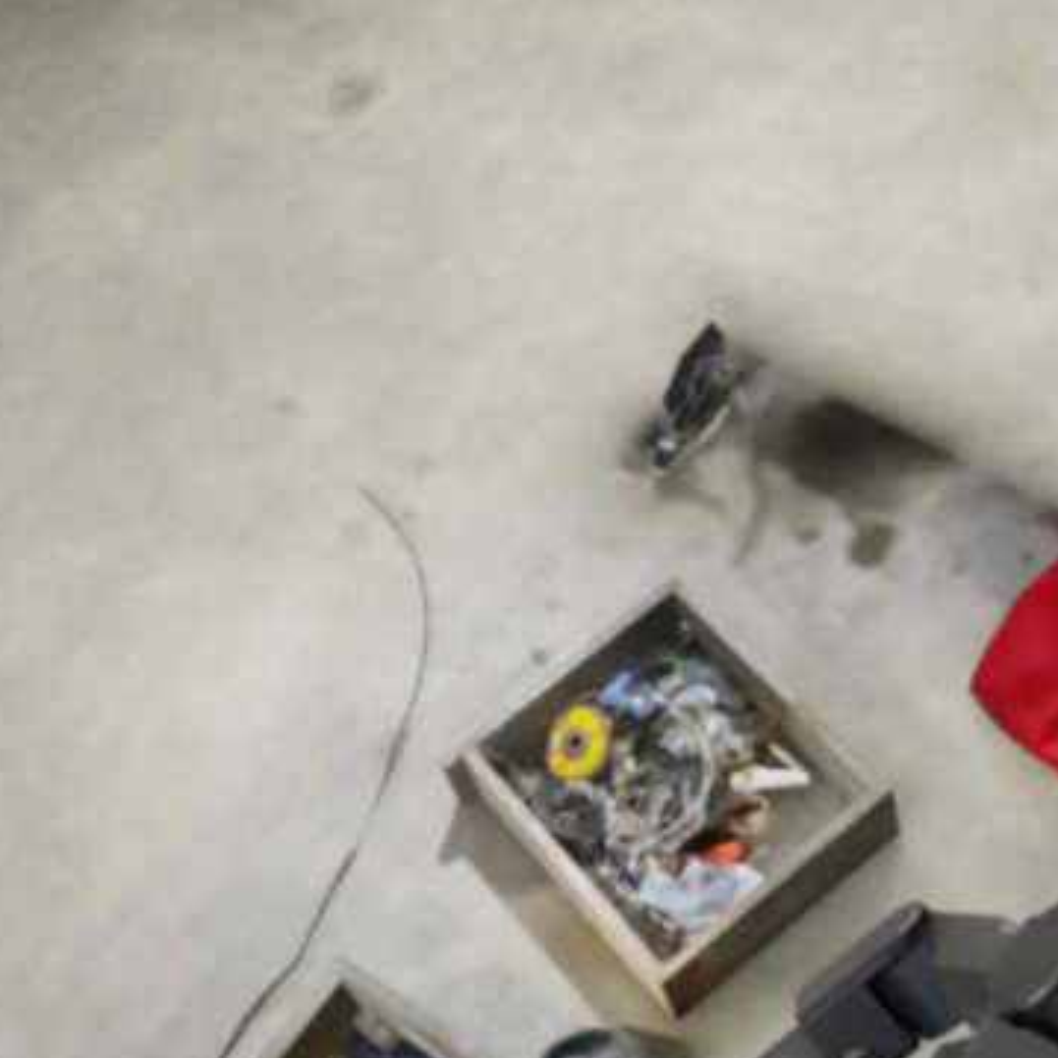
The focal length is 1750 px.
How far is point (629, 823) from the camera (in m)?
2.301
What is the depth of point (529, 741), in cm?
239.6
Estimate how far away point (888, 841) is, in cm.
225.7
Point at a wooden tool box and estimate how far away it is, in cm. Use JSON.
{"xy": [717, 962], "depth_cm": 212.9}
